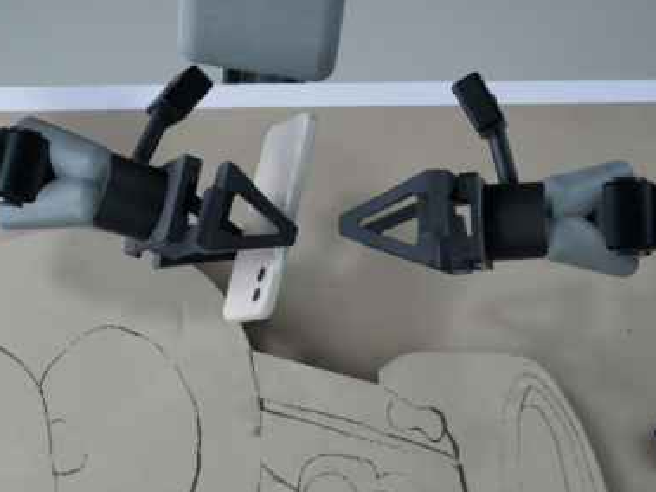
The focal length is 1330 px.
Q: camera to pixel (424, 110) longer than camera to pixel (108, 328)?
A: yep
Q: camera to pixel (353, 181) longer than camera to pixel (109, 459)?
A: yep
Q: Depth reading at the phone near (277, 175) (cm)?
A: 103.4
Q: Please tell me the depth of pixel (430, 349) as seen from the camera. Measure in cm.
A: 115.4
